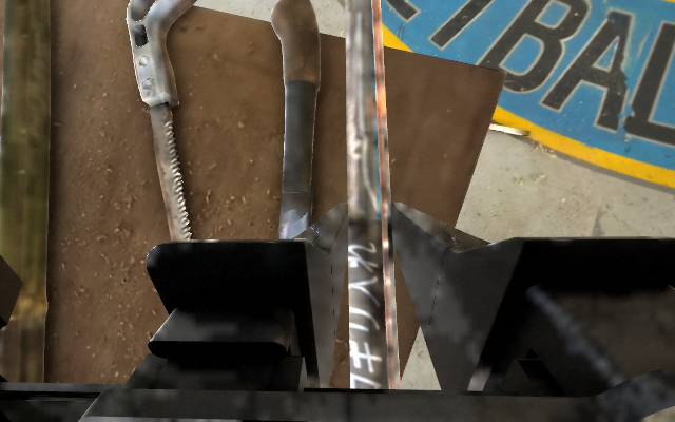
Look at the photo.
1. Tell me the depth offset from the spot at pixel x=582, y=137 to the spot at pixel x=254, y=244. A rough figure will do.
Depth difference is -84cm.
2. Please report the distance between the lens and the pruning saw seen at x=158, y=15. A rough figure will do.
The pruning saw seen at x=158, y=15 sits about 22cm away.
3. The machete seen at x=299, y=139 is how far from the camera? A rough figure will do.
About 17cm.
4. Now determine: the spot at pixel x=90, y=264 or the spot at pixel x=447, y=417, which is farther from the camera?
The spot at pixel x=90, y=264, it's more distant.
